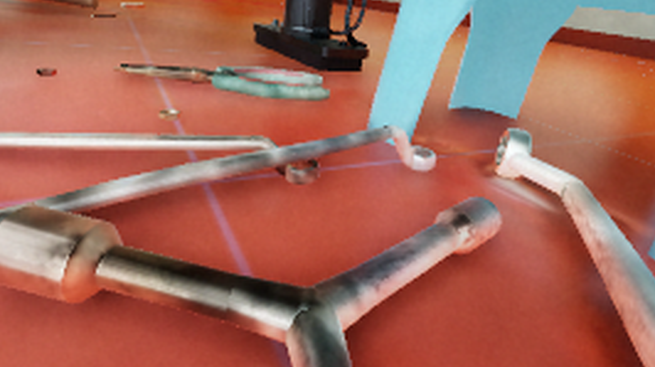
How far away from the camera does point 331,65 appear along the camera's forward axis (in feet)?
1.391

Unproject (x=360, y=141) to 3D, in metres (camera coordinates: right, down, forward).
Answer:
(0.016, -0.022, 0.175)

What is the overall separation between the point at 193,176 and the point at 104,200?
1.15 inches

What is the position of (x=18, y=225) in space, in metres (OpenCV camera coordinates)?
(-0.076, 0.009, 0.093)

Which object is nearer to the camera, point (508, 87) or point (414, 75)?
point (414, 75)

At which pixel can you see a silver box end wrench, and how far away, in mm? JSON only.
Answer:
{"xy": [134, 141], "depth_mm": 158}

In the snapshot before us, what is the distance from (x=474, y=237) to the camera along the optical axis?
13.6 cm

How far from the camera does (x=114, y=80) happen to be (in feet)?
0.906

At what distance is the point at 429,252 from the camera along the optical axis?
0.122 metres

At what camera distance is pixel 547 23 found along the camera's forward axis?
30.6 centimetres

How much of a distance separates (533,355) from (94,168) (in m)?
0.173

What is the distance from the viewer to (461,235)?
0.134m

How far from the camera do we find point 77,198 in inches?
4.84

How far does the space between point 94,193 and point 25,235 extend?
0.035 m

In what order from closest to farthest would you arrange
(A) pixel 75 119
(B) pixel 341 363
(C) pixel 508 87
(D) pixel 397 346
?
(B) pixel 341 363 → (D) pixel 397 346 → (A) pixel 75 119 → (C) pixel 508 87

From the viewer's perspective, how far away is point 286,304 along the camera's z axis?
9.2 cm

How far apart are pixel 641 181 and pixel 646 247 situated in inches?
4.05

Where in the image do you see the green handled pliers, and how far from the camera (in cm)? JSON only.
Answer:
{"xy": [309, 89], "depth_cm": 29.5}

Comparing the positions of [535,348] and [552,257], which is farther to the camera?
[552,257]
